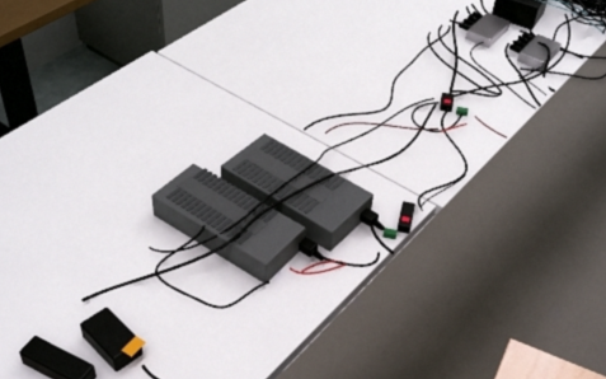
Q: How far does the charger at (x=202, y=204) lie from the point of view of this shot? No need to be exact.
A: 132 centimetres
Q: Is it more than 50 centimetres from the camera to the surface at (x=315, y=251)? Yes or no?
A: yes
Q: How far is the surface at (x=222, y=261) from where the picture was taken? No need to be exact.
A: 130 centimetres
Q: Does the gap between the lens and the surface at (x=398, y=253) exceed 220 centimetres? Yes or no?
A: no
